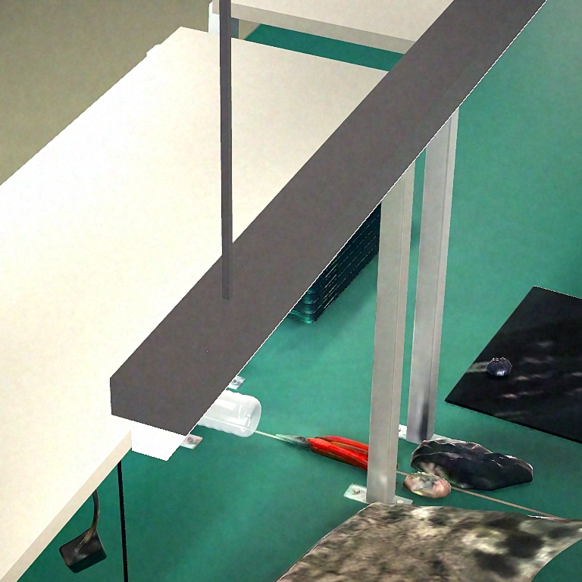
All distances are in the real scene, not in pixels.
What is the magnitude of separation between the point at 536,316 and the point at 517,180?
43.9cm

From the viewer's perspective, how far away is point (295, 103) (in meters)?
2.666

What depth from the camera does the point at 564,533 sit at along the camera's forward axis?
297.3cm

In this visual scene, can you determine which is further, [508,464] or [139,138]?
[508,464]

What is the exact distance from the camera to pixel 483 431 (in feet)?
10.412

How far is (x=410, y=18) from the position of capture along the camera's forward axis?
286.9cm

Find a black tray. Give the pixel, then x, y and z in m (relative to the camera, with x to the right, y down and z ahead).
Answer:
(320, 292), at (0.048, 0.002, 3.404)

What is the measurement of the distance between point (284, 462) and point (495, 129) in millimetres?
1075

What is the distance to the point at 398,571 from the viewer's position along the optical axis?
9.453ft

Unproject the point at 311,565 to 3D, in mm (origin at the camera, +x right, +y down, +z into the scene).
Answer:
(28, 372, 2891)

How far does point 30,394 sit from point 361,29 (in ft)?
2.953

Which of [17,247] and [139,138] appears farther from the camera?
[139,138]

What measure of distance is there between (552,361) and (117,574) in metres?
0.816

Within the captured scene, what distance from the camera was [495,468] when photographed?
10.026ft

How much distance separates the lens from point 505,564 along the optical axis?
291.2 centimetres

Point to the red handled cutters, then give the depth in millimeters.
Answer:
(342, 452), 3091 millimeters

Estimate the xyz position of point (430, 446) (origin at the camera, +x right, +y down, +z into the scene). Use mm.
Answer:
(203, 227, 3104)

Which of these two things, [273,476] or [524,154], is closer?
[273,476]

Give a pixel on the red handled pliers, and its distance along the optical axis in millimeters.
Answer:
(299,439), 3133 millimeters

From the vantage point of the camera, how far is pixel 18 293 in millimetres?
2300
